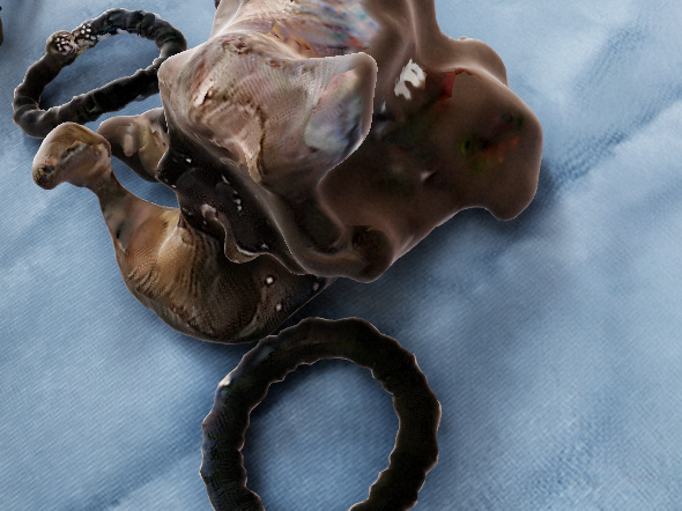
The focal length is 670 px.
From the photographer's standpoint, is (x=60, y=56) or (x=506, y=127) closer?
(x=506, y=127)

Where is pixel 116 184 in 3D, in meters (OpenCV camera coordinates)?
(-0.059, -0.019, 0.170)

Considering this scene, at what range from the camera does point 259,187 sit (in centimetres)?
13.1

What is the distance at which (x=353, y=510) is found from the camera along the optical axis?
13.8 cm

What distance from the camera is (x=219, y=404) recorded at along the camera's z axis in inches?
5.96

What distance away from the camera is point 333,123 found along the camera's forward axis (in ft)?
0.359

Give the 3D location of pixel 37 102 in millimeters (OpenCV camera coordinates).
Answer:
(-100, -52, 202)

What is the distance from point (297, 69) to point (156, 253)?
7.1 cm

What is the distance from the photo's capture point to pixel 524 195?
0.561 feet

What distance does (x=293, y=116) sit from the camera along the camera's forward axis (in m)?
0.115

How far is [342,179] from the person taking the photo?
0.459ft

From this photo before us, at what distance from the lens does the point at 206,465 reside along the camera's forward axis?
0.477ft

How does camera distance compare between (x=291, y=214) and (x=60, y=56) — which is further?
(x=60, y=56)

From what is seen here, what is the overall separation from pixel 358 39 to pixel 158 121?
65 mm

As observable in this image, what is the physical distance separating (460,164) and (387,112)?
2.5 cm

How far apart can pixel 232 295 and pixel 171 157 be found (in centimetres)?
3.7

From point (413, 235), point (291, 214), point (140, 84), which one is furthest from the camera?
point (140, 84)
